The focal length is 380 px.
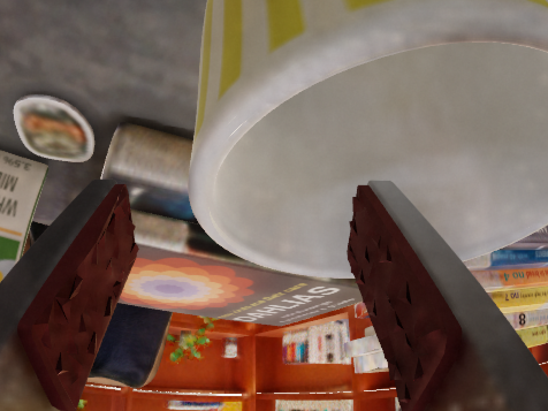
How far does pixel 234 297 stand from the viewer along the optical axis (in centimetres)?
28.8

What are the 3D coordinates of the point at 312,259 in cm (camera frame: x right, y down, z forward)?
(0.9, 1.3, 9.1)

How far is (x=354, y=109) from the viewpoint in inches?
4.65

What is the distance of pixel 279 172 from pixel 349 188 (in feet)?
0.07

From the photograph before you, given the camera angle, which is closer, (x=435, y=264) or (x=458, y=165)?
(x=435, y=264)

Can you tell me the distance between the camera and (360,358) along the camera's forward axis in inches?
16.29

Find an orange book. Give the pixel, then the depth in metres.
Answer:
[539, 278], 0.307 metres

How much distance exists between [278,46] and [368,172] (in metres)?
0.08

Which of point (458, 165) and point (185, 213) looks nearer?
point (458, 165)

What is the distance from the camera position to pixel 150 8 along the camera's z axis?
0.12 m

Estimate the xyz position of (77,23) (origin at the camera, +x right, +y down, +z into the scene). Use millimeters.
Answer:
(-75, -71, 120)

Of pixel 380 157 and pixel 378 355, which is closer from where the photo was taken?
pixel 380 157

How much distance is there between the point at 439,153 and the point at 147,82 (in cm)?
12.1

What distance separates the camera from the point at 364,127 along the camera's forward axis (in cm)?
11.5

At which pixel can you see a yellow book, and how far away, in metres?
[529, 301], 0.309 metres

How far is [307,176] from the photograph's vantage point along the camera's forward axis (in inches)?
4.03

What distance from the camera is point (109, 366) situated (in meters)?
0.72

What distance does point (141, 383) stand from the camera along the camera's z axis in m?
0.76

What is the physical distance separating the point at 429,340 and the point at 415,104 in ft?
0.30
